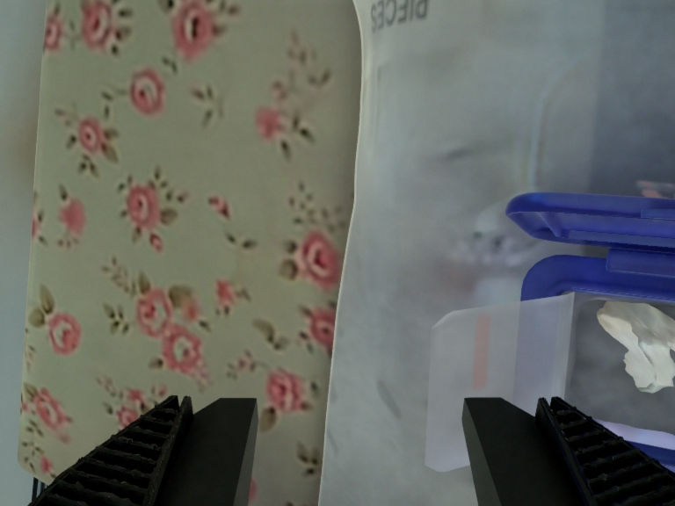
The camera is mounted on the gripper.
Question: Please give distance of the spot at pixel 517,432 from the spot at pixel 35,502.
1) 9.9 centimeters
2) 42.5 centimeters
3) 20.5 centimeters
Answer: 1

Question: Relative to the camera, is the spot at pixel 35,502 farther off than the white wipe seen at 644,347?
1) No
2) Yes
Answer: 1

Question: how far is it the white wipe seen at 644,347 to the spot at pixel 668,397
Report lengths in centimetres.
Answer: 1.7 centimeters

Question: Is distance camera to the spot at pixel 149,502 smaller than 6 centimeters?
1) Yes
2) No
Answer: 2

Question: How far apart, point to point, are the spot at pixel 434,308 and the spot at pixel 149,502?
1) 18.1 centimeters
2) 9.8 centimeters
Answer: 2

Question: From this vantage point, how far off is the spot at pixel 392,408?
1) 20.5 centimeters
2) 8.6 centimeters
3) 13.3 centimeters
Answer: 1

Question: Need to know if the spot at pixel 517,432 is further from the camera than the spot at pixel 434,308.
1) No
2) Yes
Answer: 1

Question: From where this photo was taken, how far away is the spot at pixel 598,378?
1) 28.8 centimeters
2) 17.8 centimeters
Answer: 2

